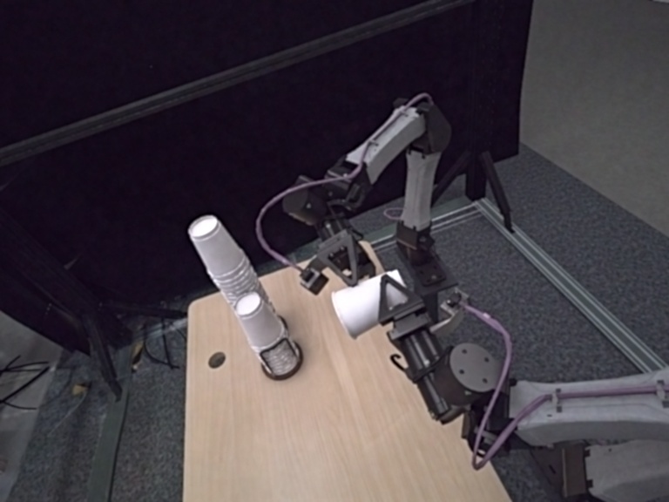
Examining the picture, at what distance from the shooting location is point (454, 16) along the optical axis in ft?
6.228

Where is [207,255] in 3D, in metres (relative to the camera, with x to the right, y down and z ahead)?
(-0.259, 0.010, 0.752)

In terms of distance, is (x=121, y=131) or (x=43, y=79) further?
(x=121, y=131)

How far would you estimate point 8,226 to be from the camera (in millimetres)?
1485

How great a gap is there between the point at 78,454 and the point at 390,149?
1933 millimetres

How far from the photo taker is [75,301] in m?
1.760

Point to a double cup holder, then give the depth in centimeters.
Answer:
(300, 362), 91.8 centimeters

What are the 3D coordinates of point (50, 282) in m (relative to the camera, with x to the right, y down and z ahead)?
(-1.283, 0.143, 1.660)

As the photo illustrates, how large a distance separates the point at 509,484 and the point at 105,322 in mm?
1929

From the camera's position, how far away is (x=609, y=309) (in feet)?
5.282

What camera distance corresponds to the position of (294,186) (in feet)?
2.147

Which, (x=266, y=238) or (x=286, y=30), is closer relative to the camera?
(x=286, y=30)

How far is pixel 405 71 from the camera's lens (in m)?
2.010

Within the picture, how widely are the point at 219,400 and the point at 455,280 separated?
0.685 meters

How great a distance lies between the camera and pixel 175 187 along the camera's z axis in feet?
6.826

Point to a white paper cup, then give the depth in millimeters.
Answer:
[258, 319], 776 millimeters

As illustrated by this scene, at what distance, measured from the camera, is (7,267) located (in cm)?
166.9

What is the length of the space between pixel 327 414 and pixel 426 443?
219mm

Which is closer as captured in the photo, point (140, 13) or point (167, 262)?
point (140, 13)
